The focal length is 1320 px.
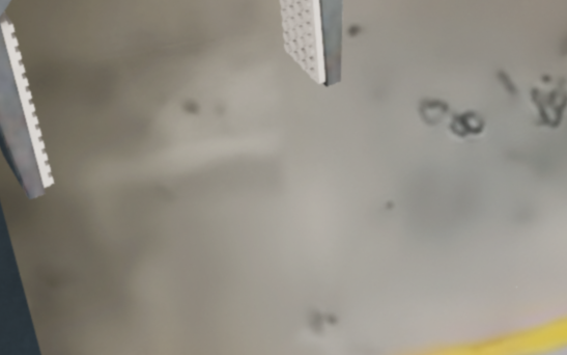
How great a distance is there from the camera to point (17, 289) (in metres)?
1.048

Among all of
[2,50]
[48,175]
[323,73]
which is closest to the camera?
[2,50]

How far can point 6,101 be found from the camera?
33.7 cm

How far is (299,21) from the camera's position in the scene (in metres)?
0.380

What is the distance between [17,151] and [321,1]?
0.306 feet

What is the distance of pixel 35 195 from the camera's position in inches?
14.11

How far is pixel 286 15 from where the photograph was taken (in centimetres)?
38.8

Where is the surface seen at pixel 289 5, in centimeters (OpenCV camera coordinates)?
(0.2, -5.0, 38.5)

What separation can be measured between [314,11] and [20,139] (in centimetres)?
8.9

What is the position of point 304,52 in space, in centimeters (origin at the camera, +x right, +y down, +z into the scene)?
(0.6, -3.6, 38.6)

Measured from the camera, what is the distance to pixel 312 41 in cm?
37.8

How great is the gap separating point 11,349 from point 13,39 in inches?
28.63

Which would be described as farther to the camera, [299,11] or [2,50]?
[299,11]

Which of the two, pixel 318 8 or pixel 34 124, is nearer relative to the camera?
pixel 34 124

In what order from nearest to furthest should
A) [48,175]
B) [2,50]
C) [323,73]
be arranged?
[2,50] → [48,175] → [323,73]

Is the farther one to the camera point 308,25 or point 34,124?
point 308,25

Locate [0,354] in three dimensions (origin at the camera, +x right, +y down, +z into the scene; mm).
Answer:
(-219, 137, 1019)

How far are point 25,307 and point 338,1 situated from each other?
2.367ft

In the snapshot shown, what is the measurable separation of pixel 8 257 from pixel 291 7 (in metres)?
0.724

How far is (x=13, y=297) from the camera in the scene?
3.427ft

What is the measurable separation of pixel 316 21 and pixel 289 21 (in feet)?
0.053

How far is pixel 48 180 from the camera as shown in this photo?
359mm

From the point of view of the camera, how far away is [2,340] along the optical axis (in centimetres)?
102.5
